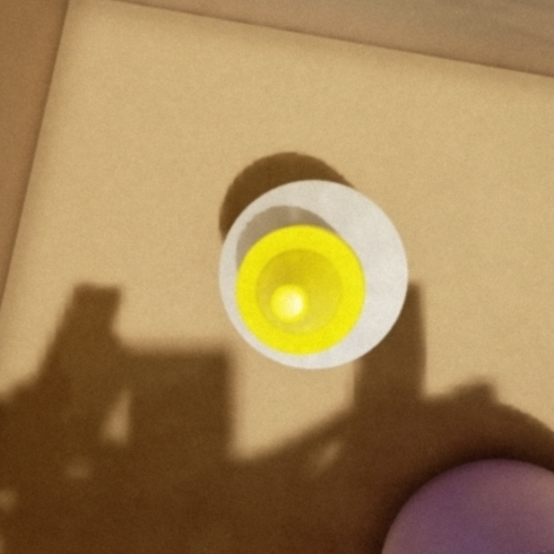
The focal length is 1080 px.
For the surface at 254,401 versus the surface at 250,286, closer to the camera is the surface at 250,286.
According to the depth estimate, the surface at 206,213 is 29.1 cm from the camera.
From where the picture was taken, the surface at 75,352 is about 29.6 cm away.
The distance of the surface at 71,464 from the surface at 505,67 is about 15.8 cm.
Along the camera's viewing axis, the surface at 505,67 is 27.8 cm out.
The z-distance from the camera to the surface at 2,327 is 29.8 cm.
